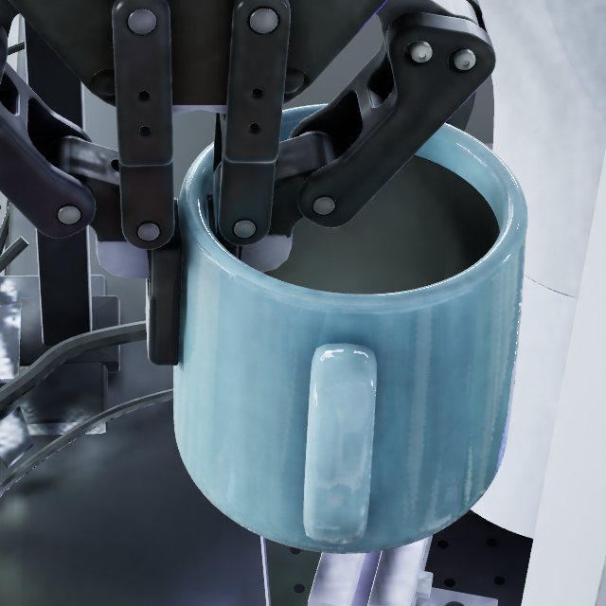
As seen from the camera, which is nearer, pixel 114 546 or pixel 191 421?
pixel 191 421

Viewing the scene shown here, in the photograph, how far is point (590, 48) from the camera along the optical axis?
30.84 inches

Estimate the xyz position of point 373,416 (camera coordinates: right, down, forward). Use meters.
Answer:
(0.015, 0.024, 0.425)

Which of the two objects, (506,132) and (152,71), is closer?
(152,71)

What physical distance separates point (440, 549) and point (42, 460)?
21.9 cm

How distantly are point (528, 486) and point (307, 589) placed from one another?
12.8cm

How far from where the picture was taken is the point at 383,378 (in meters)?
0.443

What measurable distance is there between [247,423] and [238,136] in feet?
0.237

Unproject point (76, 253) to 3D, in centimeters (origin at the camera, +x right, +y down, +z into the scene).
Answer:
(-12.4, -2.7, 107.3)

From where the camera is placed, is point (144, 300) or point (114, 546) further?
point (144, 300)

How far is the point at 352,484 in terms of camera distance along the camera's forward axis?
42.5 cm

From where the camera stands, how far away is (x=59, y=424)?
1.076 meters

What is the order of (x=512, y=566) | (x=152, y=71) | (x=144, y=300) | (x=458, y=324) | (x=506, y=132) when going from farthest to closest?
(x=144, y=300)
(x=512, y=566)
(x=506, y=132)
(x=458, y=324)
(x=152, y=71)

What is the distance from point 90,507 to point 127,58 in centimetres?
65.4

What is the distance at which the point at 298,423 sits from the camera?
0.452 metres

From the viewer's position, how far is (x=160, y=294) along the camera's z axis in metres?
0.460

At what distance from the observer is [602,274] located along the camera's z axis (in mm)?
138

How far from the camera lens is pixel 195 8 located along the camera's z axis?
0.412 metres

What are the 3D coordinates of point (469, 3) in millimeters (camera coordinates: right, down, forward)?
(37, -66, 435)

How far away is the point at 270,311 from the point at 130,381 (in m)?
0.684

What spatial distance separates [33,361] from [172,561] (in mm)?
161

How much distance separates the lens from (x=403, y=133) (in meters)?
0.435

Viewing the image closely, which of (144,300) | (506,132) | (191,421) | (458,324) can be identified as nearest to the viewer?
(458,324)
